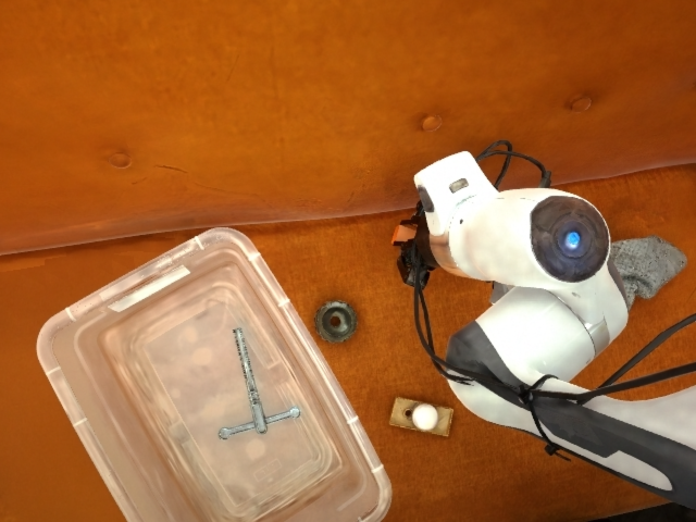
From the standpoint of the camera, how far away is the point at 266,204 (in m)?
0.722

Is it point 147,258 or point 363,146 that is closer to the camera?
point 363,146

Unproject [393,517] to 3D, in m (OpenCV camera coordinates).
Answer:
(0.065, 0.369, 0.819)

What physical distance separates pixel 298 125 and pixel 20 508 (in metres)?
0.625

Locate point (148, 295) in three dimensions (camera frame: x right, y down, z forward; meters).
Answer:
(-0.256, 0.044, 0.730)

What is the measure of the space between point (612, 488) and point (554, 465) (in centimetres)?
11.2

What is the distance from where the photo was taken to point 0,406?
0.761 meters

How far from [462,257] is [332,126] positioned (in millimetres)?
199

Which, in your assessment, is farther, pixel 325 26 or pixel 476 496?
pixel 476 496

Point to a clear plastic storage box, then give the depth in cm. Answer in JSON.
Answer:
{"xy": [293, 474], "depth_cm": 79.1}

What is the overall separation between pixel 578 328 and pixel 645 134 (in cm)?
37.5

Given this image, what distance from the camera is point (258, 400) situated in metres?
0.780

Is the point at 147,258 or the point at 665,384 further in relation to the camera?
the point at 665,384

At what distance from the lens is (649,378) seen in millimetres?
338

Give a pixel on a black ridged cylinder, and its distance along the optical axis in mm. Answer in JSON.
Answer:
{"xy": [348, 311], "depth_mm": 793}

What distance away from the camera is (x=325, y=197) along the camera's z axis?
27.91 inches

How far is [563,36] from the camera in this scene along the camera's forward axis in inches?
22.59

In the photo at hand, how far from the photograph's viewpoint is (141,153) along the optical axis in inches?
23.55

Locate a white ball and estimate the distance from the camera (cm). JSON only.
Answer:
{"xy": [420, 415], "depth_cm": 79.0}

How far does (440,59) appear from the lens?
569mm
